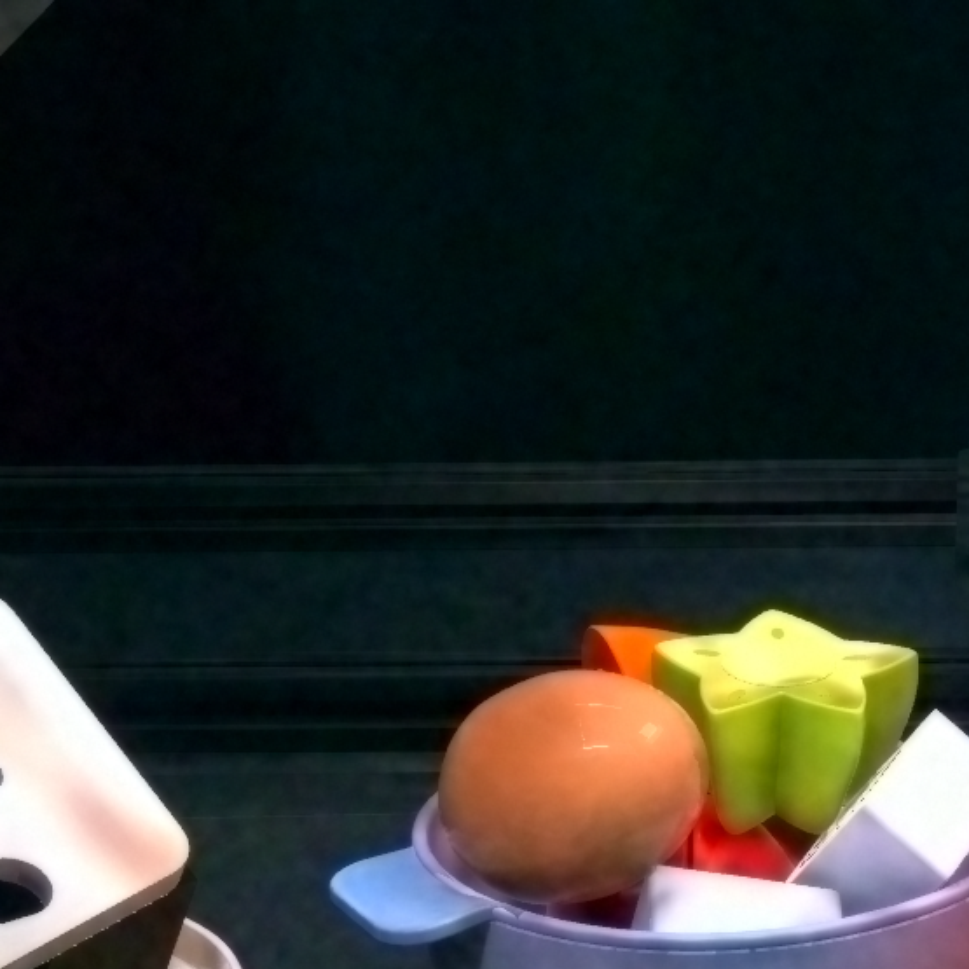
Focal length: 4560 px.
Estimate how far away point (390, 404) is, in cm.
130.2
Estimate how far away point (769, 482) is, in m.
1.25
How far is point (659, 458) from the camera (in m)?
1.31
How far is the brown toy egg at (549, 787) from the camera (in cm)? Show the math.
Actual span ≈ 5.1 cm
Endpoints: (438, 787), (708, 787)
Apparent span = 708 - 438 = 270 px
Depth = focal length · actual span / apparent span = 4560 · 5.1 / 270 = 86.1 cm
